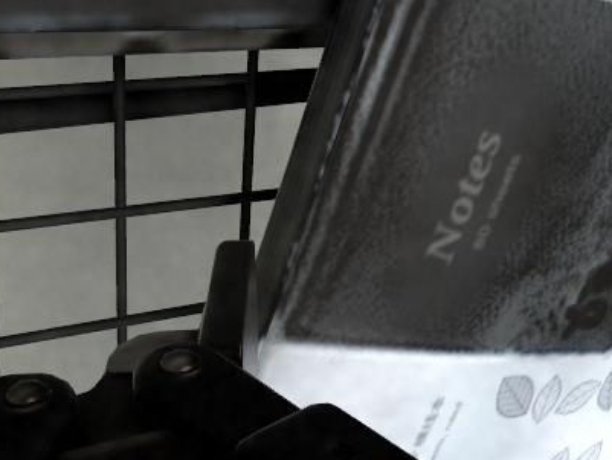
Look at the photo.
Query: What's the depth to the point at (209,0)?
Result: roughly 153 mm
Query: I need to know if the black shopping cart at (125,100) is closer than 100 mm to the camera.
Result: no
Query: Say which is more distant from the camera: the point at (237,268) or the point at (524,422).
Result: the point at (524,422)
Query: How far away does the point at (363,165) sit from the point where this was shot?
Result: roughly 160 mm
Query: Of the point at (168,5) and the point at (489,304), which lies nearer to the camera?
Result: the point at (168,5)
